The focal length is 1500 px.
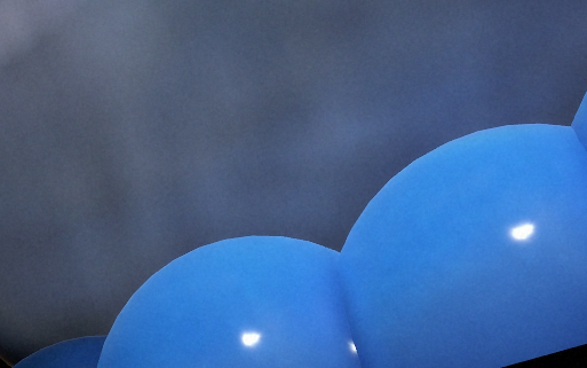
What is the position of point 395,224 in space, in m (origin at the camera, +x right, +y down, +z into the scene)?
(0.031, 0.012, 0.454)

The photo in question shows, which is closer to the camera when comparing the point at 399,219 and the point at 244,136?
the point at 399,219

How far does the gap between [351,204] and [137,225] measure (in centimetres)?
7.9

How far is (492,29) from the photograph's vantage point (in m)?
0.526

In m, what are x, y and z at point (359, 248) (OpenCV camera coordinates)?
(0.021, 0.020, 0.465)

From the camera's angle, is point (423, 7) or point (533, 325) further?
point (423, 7)

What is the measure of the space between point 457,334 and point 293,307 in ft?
0.186

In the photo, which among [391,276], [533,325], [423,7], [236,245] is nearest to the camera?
[533,325]

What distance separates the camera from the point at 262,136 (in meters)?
0.540

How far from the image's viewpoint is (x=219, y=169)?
21.45 inches

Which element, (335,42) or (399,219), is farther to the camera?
(335,42)

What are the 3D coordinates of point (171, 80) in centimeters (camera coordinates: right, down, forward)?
(-4.4, -3.7, 53.9)

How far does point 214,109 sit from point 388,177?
0.220 feet

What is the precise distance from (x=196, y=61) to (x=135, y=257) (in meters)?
0.078

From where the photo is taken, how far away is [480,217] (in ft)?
1.423

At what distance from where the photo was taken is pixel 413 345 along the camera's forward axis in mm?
435

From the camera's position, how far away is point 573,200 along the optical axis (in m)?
0.431

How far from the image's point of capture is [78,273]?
55.9cm

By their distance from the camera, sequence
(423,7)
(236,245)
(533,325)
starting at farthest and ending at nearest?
(423,7) > (236,245) > (533,325)

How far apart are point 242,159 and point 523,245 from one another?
14.8cm

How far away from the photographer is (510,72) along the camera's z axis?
0.530 m

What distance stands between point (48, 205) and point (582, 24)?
8.03 inches

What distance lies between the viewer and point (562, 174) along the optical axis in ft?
1.436
